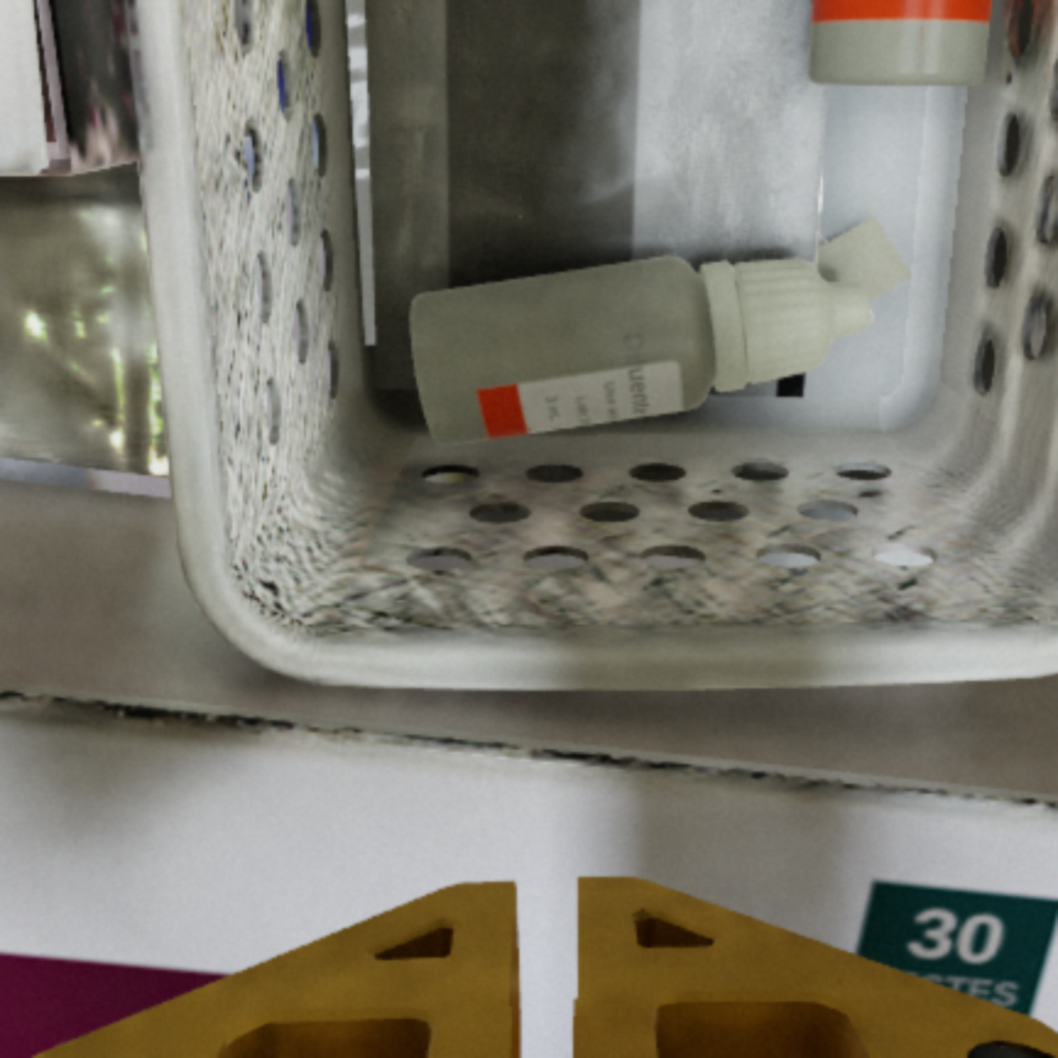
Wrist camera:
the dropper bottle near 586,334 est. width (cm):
2.2
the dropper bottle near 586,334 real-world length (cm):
4.3
